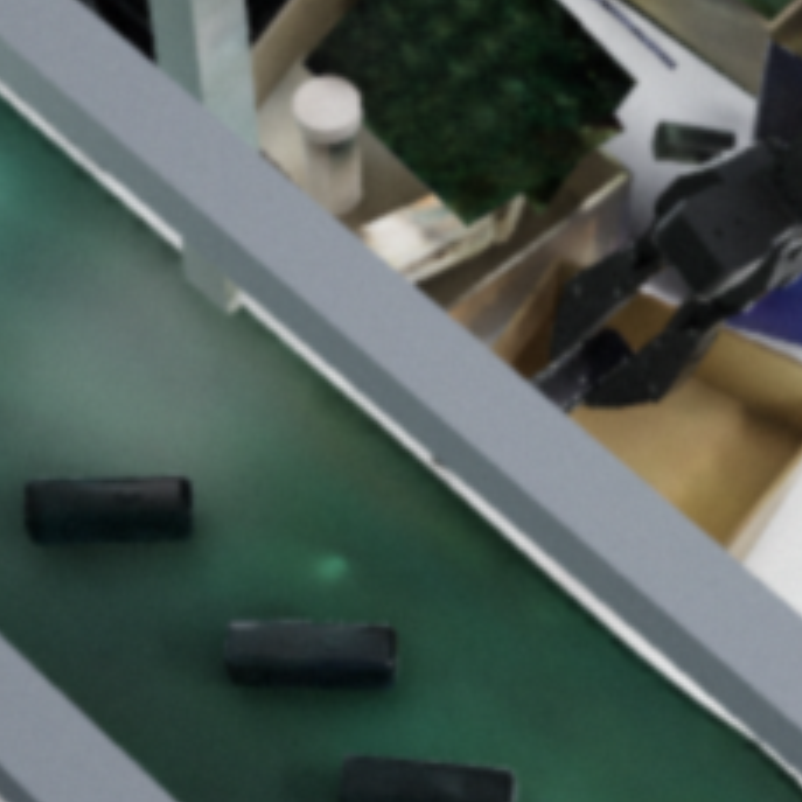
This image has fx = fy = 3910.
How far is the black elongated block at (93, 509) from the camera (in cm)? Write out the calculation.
True span ≈ 9.8 cm
Edge pixels: (24, 512), (195, 507)
Span in pixels = √((195 − 24)² + (512 − 507)²) = 171 px
Depth = focal length × true span ÷ span in pixels = 3910 × 9.8 ÷ 171 = 224.1 cm
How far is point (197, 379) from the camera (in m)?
2.33
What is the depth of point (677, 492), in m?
2.29
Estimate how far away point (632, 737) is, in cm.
222.0
